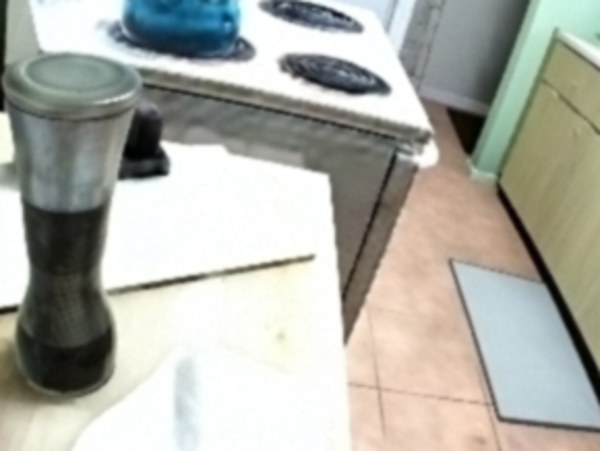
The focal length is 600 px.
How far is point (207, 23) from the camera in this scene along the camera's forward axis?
2.651 ft

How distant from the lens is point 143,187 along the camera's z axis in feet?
1.716

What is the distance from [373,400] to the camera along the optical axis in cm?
163.4

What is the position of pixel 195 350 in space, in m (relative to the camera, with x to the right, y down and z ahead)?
(-0.067, 0.081, 0.374)

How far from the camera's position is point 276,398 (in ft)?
1.185

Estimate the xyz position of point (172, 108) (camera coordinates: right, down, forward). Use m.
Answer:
(-0.179, -0.167, 0.822)

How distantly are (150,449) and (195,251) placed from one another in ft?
0.629

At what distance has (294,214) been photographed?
1.845ft

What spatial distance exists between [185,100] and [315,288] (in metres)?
0.444

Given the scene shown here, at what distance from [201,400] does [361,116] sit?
0.574 m

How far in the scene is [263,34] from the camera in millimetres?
1043

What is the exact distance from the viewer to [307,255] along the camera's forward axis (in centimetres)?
49.9

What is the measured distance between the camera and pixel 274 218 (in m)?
0.533
